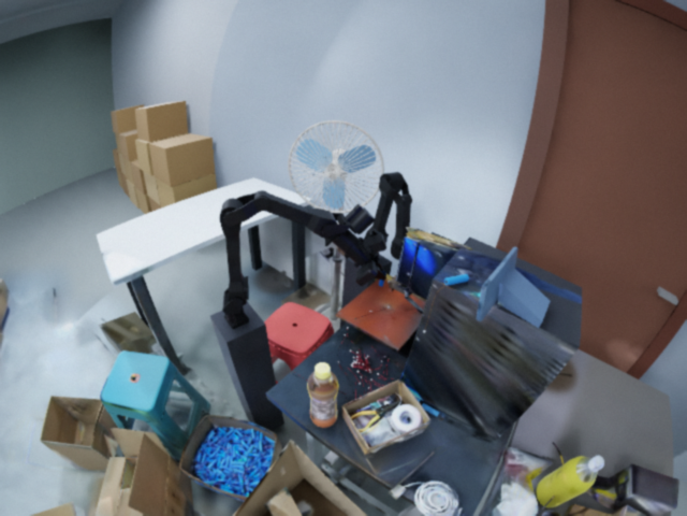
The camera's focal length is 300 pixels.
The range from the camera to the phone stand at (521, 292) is 46.2 cm.
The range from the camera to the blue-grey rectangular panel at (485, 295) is 41.7 cm.
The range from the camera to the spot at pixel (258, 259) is 233.6 cm.
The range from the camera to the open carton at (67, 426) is 88.9 cm.
